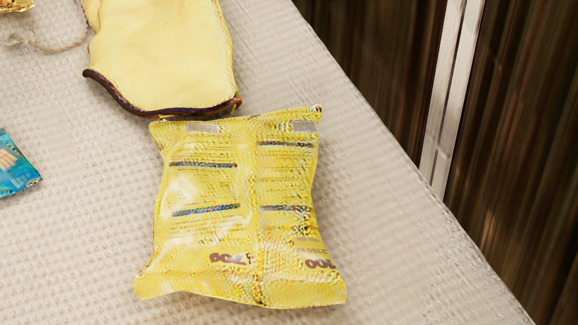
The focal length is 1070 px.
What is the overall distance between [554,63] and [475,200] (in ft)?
1.151

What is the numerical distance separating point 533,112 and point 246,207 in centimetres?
46.3

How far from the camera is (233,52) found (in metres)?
1.160

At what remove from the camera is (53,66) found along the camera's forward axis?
1.135m

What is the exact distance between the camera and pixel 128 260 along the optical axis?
3.199 feet

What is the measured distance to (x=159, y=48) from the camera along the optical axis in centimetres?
111.2

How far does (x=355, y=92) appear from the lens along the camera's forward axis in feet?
3.696

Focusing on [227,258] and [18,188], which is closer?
[227,258]

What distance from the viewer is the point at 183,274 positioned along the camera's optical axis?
920mm

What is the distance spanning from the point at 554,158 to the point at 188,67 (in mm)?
450

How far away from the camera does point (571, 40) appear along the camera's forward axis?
1.142m

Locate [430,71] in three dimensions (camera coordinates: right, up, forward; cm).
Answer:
(19.8, 12.7, 149.8)

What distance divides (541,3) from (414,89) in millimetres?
384

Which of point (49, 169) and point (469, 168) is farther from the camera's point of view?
point (469, 168)

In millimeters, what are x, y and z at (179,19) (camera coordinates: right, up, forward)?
(-114, 150, 1123)

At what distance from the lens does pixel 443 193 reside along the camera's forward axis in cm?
161.0

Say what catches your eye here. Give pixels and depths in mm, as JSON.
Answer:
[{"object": "yellow snack bag", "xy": [206, 200], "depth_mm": 955}]

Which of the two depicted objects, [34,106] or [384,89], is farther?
[384,89]
